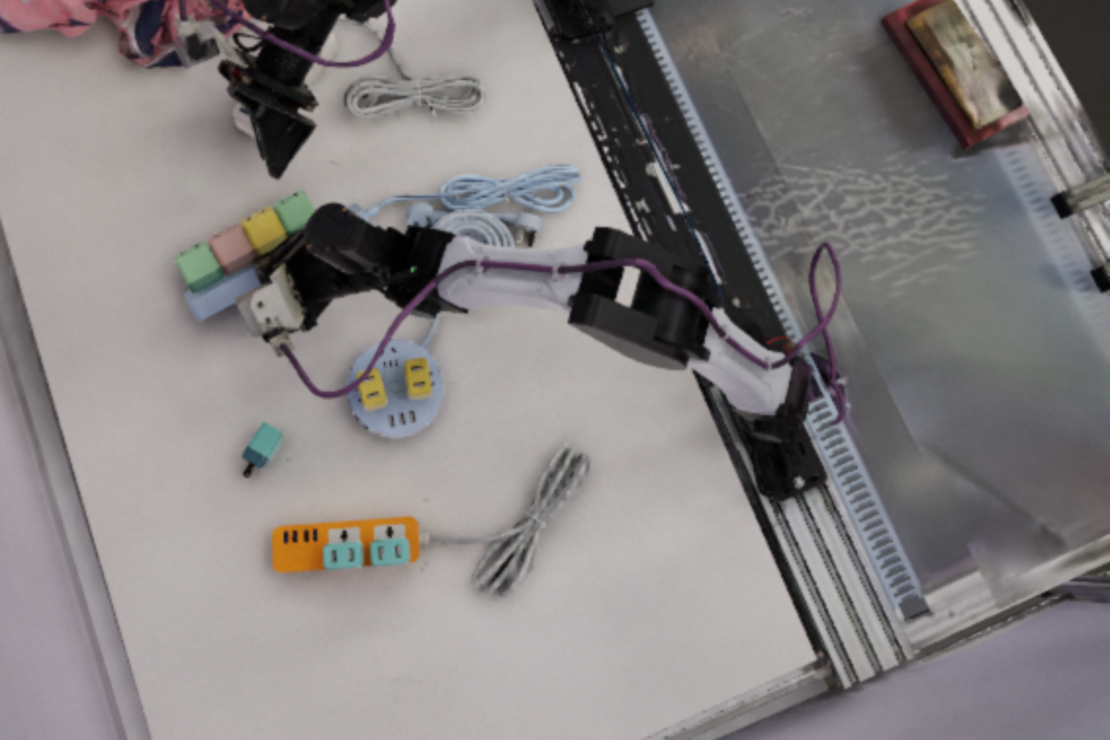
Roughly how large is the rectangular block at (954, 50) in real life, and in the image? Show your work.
True size ≈ 16.3 cm
Edge pixels: (927, 9), (999, 117)
Size in pixels = √((999 − 927)² + (117 − 9)²) = 130 px
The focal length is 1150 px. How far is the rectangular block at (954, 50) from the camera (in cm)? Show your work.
Depth = focal length × true size / size in pixels = 1150 × 16.3 / 130 = 144.2 cm
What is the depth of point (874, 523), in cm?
132.4
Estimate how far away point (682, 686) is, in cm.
126.5
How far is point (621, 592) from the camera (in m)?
1.289
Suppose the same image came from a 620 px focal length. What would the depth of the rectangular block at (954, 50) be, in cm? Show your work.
Depth = focal length × true size / size in pixels = 620 × 16.3 / 130 = 77.7 cm
